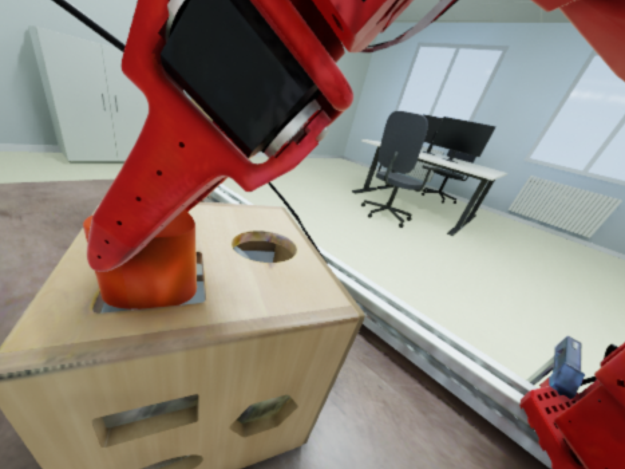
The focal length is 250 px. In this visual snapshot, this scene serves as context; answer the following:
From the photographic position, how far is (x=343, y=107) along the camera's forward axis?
0.215 ft

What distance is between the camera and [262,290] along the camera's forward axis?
0.123 m

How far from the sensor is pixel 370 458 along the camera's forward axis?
7.41 inches

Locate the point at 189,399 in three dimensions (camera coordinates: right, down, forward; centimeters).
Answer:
(-6.6, 8.7, 12.2)

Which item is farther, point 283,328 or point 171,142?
point 283,328

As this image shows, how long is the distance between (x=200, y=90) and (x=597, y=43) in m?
0.135

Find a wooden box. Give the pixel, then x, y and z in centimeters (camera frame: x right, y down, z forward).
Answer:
[123,434], at (-8.5, 9.0, 10.2)

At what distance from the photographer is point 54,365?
0.231 feet

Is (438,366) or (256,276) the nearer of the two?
(256,276)

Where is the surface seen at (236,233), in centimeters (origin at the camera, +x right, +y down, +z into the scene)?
(-5.4, 0.0, 16.6)

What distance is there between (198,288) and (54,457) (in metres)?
0.141

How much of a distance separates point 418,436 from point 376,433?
0.126 feet

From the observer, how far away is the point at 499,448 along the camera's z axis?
0.223 metres

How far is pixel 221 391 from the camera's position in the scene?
0.358 feet

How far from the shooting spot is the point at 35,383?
7.0cm

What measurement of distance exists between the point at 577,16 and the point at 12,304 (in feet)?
1.397

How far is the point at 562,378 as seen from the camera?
0.225 meters

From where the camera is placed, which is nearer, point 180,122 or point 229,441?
point 180,122
